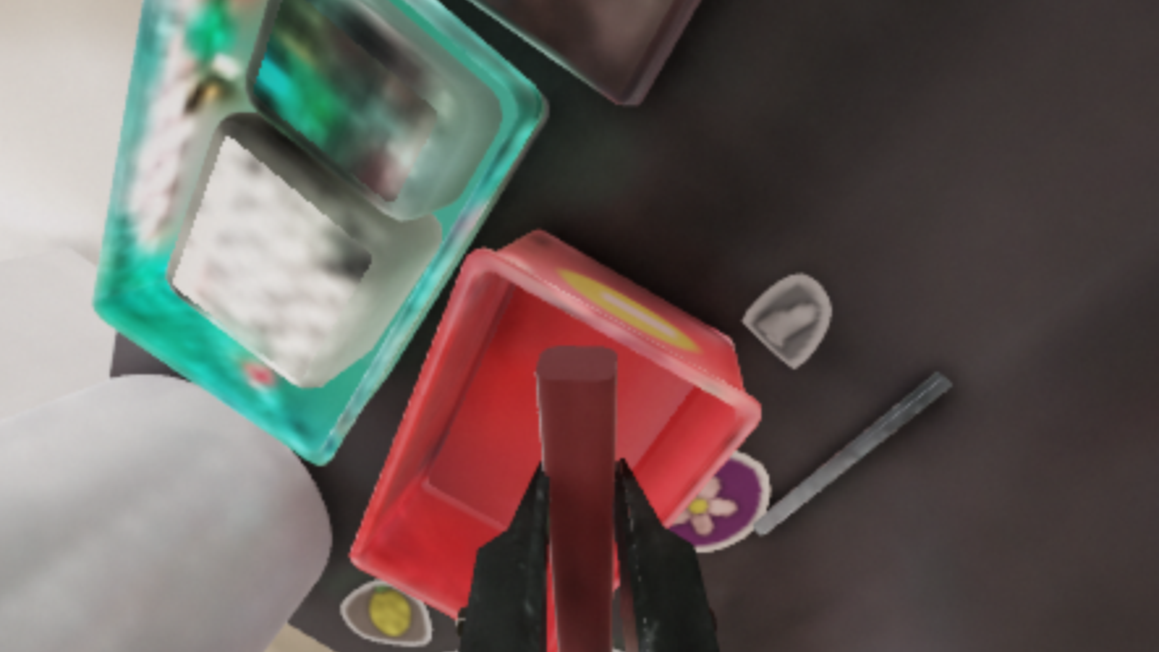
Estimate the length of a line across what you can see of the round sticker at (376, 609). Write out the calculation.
Real size ≈ 5.4 cm
Endpoints: (348, 594), (428, 639)
Size in the image = sqrt((428 - 348)^2 + (639 - 594)^2) = 92 px
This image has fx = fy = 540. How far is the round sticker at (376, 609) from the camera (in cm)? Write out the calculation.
Distance from the camera = focal length * real size / size in the image = 540 * 5.4 / 92 = 31.7 cm
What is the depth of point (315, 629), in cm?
34.0
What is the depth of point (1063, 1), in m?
0.14
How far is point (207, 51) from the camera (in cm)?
14.7
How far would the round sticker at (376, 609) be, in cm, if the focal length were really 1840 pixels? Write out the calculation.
Distance from the camera = focal length * real size / size in the image = 1840 * 5.4 / 92 = 108.0 cm
